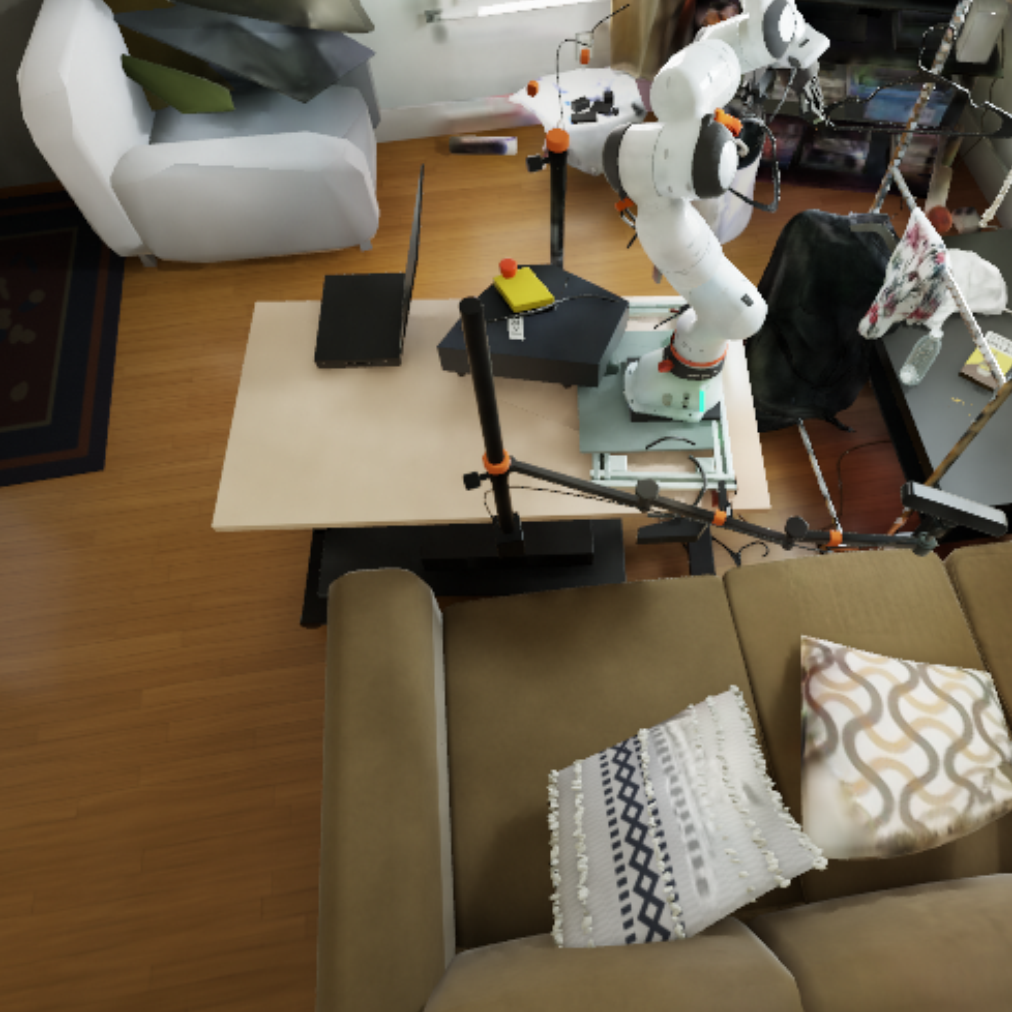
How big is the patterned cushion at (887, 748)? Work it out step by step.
Real size ≈ 40.7 cm
Edges: (801, 748), (1009, 748)
Size in pixels = 1009 - 801 = 208 px
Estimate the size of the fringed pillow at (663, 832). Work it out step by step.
Real size ≈ 45.3 cm
Edges: (552, 886), (771, 782)
Size in pixels = √((771 - 552)² + (886 - 782)²) = 242 px
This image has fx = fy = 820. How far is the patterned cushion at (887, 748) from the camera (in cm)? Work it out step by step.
Depth = focal length × real size / size in pixels = 820 × 40.7 / 208 = 160.5 cm
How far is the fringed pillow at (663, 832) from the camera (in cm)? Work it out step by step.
Depth = focal length × real size / size in pixels = 820 × 45.3 / 242 = 153.5 cm
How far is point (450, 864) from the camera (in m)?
1.667
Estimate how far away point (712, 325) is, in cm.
153.9
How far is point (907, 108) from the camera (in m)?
2.990
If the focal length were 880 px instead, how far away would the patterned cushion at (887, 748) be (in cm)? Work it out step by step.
Depth = focal length × real size / size in pixels = 880 × 40.7 / 208 = 172.2 cm
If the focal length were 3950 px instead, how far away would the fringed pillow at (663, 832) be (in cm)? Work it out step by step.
Depth = focal length × real size / size in pixels = 3950 × 45.3 / 242 = 739.4 cm
